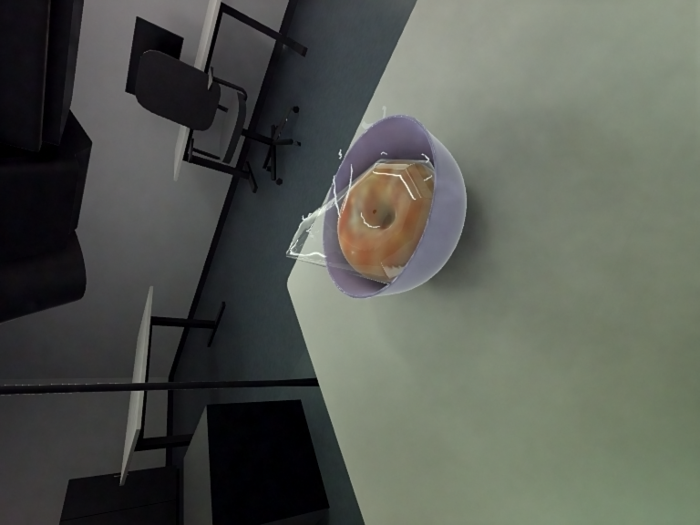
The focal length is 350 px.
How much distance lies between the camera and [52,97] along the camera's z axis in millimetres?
159

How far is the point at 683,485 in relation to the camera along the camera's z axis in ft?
0.461

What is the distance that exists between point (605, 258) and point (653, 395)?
0.211ft

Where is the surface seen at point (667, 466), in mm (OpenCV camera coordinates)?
(131, 84, 145)

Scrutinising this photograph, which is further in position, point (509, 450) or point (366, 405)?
point (366, 405)

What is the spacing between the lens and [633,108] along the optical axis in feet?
0.580

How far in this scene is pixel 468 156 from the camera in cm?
26.2

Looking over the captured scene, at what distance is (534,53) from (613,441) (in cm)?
22.9

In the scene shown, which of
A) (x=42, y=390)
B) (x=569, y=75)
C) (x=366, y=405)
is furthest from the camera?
(x=42, y=390)

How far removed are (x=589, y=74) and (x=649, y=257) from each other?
4.32 inches

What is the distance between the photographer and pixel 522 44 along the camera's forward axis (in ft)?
0.780

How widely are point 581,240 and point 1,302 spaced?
1.154 feet

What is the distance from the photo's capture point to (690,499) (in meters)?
0.138

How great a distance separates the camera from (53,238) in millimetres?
217

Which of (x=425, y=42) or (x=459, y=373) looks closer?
(x=459, y=373)

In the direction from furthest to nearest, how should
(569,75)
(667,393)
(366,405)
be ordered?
(366,405) > (569,75) > (667,393)

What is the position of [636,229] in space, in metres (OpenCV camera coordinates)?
(0.137, -0.016, 0.167)

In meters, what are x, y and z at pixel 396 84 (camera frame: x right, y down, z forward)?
(0.047, -0.182, 0.357)

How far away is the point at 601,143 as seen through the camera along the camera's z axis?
18.6 cm

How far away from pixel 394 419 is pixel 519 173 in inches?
8.10

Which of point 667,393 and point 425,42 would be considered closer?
point 667,393

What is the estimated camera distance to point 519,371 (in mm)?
203

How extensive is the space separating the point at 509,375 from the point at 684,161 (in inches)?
5.29
